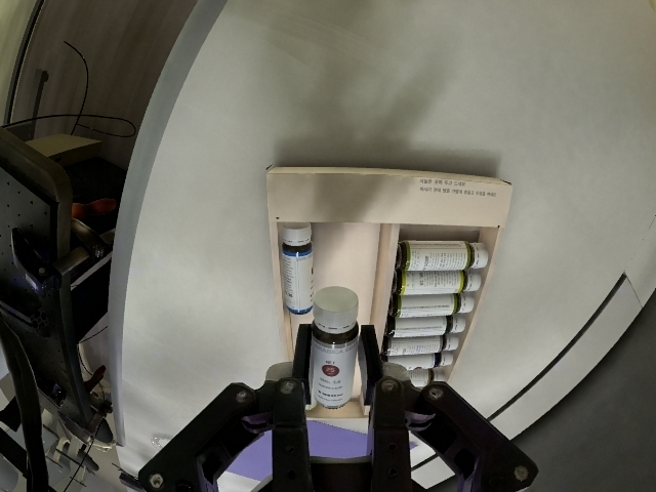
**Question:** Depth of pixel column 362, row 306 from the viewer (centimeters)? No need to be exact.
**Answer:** Close to 26 centimeters.

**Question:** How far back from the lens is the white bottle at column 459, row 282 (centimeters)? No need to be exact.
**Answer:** The camera is 22 centimeters from the white bottle at column 459, row 282.

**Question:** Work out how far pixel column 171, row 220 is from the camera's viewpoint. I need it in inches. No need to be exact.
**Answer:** Pixel column 171, row 220 sits about 9 inches away.

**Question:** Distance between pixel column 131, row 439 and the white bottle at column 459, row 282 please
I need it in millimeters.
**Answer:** I get 722 millimeters.

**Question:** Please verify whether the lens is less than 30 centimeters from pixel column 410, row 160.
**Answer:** Yes.

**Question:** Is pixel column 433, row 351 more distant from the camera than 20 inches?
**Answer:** No.

